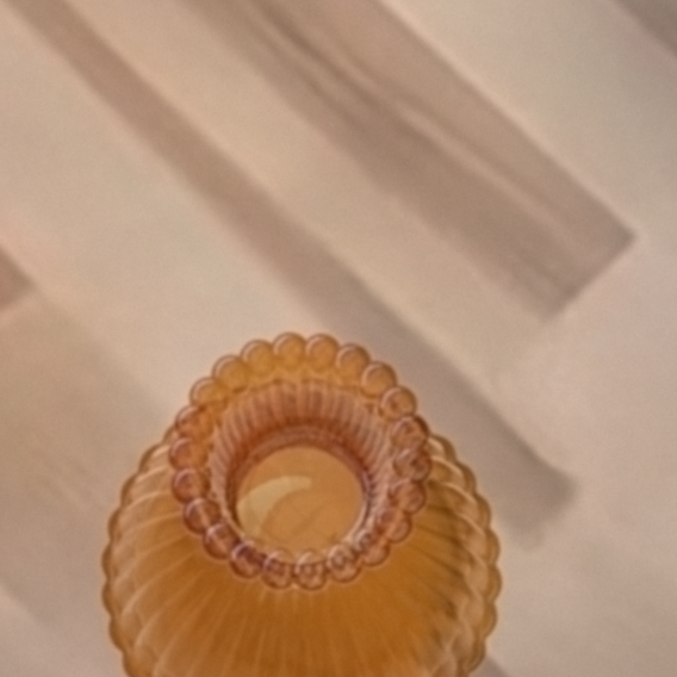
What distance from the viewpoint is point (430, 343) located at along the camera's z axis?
16.89 inches

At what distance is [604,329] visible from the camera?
16.93 inches

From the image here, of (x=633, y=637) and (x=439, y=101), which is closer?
(x=633, y=637)

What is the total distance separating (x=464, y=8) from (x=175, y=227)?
0.232 feet

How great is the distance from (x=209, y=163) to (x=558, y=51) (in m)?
0.071

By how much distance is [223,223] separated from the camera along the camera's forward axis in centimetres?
43.5

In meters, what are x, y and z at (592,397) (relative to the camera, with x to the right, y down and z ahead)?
(0.047, 0.011, 0.426)

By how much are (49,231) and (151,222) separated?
0.063ft

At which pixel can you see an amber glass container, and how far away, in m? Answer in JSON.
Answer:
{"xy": [328, 522], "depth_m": 0.351}

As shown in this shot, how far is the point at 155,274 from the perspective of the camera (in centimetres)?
43.2

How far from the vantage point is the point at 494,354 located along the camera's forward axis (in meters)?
0.428

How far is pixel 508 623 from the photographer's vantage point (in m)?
0.414

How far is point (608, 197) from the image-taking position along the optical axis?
437 millimetres

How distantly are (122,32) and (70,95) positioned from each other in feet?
0.053

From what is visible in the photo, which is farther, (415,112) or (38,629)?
(415,112)

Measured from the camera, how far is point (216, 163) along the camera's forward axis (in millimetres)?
438

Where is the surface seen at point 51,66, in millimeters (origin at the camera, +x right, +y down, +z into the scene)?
(-55, -52, 443)
